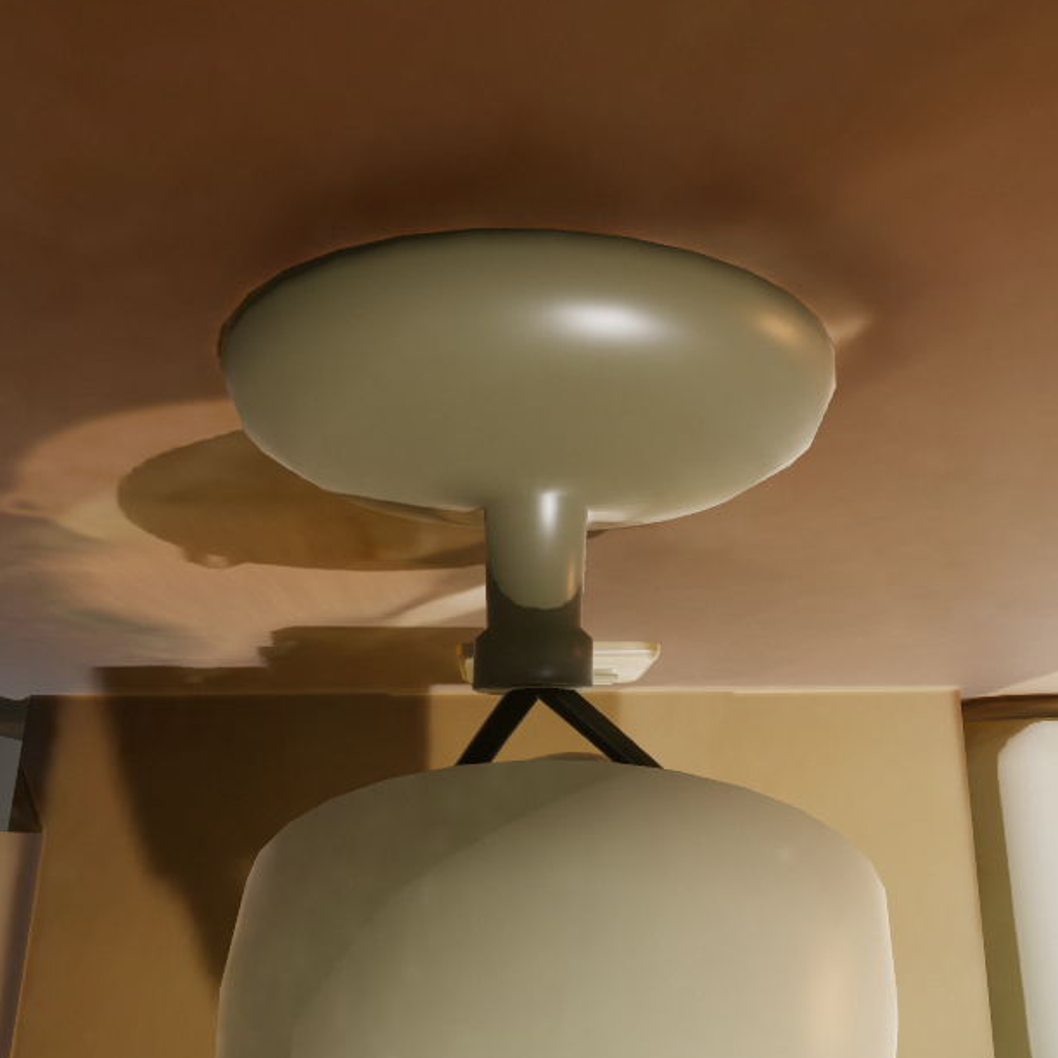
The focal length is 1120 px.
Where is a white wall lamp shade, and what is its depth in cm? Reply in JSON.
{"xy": [452, 1036], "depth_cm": 14.0}
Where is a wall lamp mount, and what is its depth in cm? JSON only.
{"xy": [640, 412], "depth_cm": 17.1}
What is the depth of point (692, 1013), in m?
0.144
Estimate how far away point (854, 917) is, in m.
0.170
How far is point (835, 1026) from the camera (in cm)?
15.7
